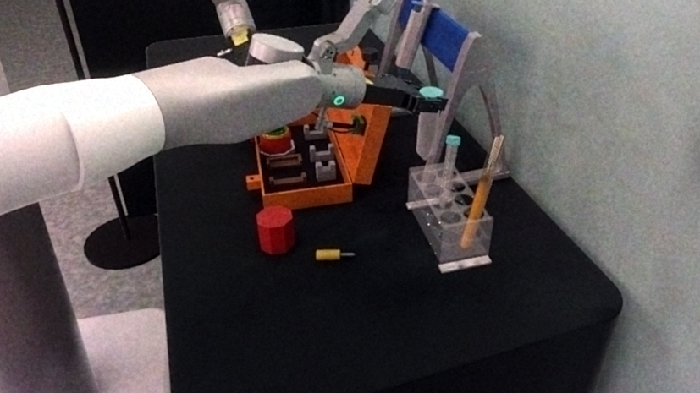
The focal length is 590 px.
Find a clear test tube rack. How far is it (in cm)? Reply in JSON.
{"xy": [447, 232], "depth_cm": 82.0}
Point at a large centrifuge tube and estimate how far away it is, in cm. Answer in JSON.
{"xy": [426, 138], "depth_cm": 86.9}
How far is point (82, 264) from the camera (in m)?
1.907
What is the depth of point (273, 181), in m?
1.004
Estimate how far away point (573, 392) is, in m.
0.855
